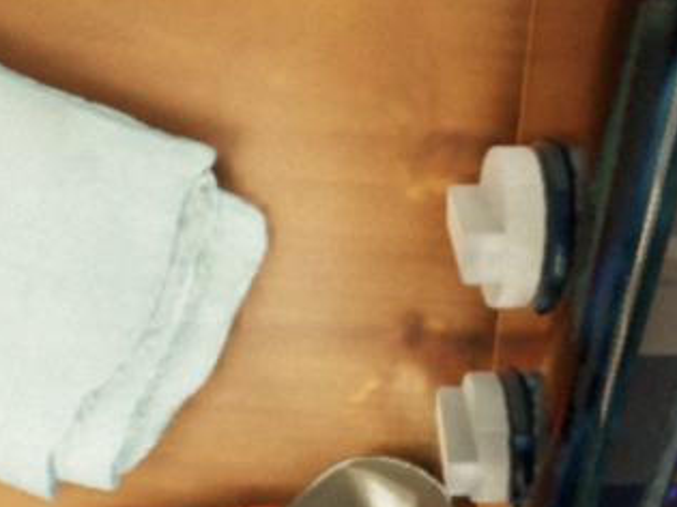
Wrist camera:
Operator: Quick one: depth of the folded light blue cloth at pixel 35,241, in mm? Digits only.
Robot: 118
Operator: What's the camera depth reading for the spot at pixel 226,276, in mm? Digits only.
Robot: 122
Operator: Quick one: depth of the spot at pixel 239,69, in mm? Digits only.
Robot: 108
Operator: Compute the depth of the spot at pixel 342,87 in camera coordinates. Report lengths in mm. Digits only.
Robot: 106
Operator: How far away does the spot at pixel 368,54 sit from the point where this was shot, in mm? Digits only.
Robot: 103
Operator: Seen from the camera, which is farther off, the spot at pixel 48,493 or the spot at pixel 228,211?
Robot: spot at pixel 48,493
